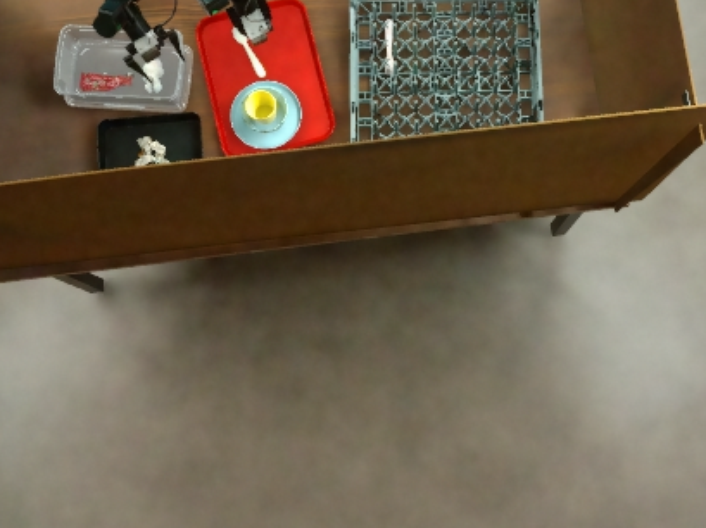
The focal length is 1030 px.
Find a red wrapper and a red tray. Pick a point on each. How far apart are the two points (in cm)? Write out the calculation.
Red wrapper: pixel (100, 80), depth ≈ 270.4 cm
Red tray: pixel (304, 78), depth ≈ 273.1 cm
Gap across the image ≈ 53.3 cm
Depth gap = 273.1 − 270.4 = 2.7 cm
Straight-line distance = √(gap across the image² + depth gap²) = √(53.3² + 2.7²) = 53.4 cm
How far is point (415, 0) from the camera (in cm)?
276.7
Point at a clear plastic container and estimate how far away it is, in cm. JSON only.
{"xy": [189, 56], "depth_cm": 273.9}
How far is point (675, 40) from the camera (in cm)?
207.6
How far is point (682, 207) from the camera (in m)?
3.477
